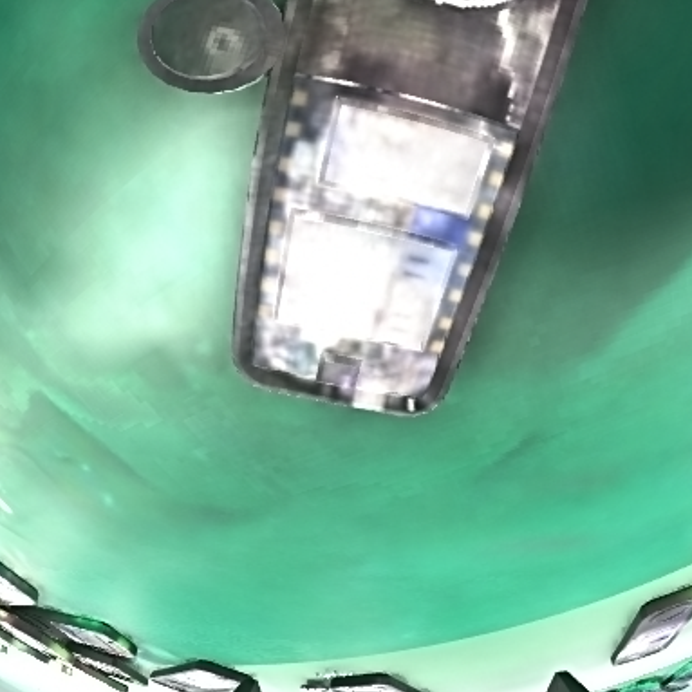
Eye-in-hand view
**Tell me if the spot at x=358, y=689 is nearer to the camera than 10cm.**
no

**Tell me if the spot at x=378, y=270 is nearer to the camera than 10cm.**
yes

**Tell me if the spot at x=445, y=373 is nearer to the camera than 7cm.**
no

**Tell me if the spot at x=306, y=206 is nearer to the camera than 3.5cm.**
no

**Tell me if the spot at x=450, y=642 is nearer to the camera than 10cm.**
no

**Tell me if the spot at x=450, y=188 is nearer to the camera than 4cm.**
no

